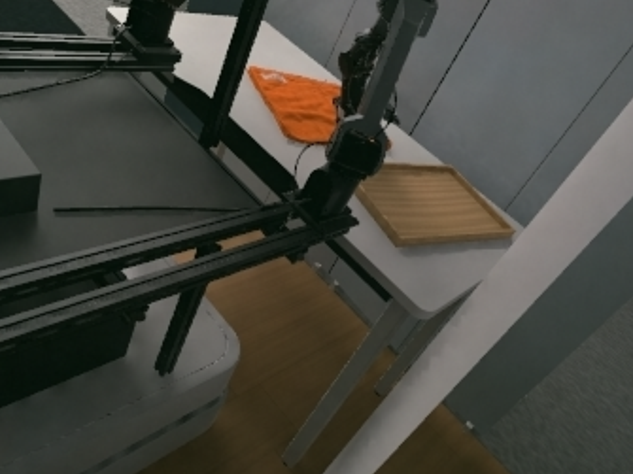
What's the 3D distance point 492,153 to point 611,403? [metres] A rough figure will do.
1.4 m

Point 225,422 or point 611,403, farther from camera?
point 611,403

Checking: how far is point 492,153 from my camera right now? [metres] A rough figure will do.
1.6 m

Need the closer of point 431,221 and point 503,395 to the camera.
point 431,221

